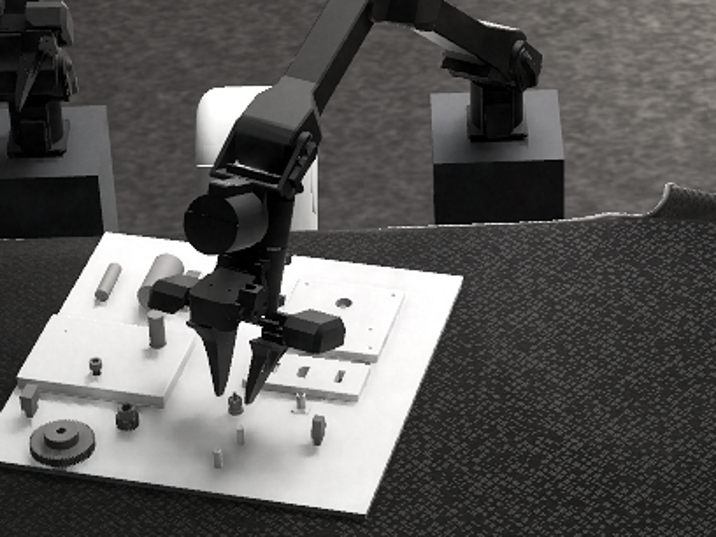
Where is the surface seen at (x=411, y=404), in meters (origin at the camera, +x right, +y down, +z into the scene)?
(0.051, 0.130, 3.026)

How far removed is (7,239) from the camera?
3291 mm

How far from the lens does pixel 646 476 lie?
9.613 feet

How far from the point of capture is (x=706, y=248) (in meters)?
3.224

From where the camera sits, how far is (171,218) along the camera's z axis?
4.710 m

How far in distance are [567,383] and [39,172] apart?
67.9cm

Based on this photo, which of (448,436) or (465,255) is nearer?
(448,436)

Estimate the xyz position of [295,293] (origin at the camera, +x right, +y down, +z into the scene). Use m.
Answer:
(-0.062, 0.026, 3.163)

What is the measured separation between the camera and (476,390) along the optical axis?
304.8cm

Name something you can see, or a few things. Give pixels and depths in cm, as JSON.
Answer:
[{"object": "grey round disc", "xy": [55, 441], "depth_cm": 296.5}]

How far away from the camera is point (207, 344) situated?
2.997m

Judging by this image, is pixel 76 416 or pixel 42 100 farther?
pixel 42 100

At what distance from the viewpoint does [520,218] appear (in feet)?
11.220

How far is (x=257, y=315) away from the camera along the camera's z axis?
9.552ft

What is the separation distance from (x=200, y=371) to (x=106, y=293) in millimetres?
156

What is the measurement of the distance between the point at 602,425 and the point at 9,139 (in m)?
0.808

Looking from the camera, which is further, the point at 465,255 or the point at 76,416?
the point at 465,255

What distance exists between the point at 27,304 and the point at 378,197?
1590mm
